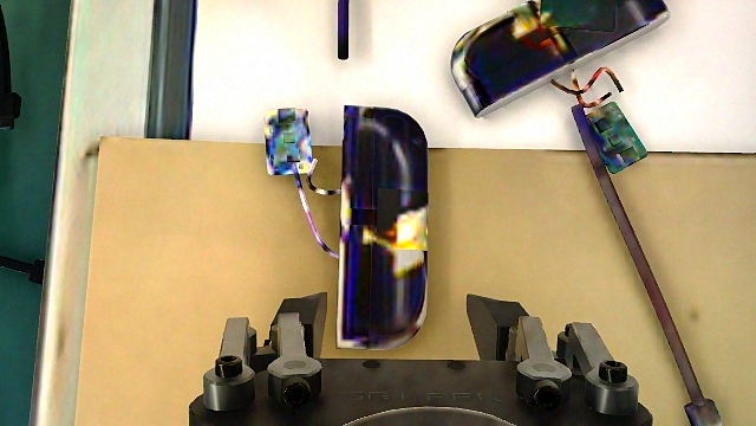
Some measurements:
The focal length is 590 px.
Robot: what's my move to pixel [351, 187] in my own frame, on all axes?
Answer:
Left by 19 mm, up by 43 mm and forward by 19 mm
Per the end effector's camera, does it need to go up or down to point at pixel [208, 205]?
Answer:
Up
Which way should you move, and how far in each direction, so you point directly at pixel [588, 76]?
Answer:
Right by 93 mm and up by 92 mm
find the forward offset of pixel [588, 76] from the fingertips along the gripper's pointing direction
Answer:
56 mm
Where does pixel [208, 205] sit laterally compared with the fingertips?
Answer:
Left by 82 mm
